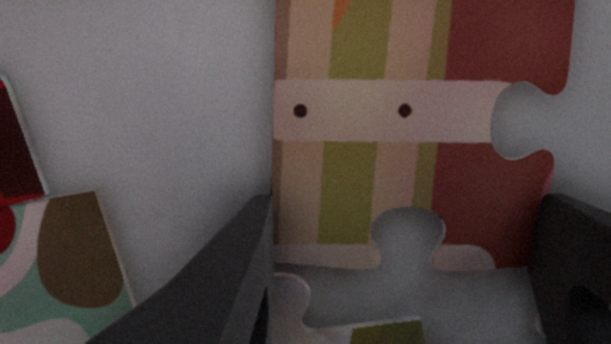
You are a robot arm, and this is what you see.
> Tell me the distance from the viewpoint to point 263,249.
It's roughly 6.4 cm from the lens.
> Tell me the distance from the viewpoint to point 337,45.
It's roughly 7.8 cm from the lens.
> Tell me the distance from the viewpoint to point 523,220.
It's roughly 8.4 cm from the lens.
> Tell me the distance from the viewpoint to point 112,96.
It's roughly 8.2 cm from the lens.
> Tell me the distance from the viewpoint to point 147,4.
It's roughly 7.9 cm from the lens.
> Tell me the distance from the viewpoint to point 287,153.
It's roughly 8.2 cm from the lens.
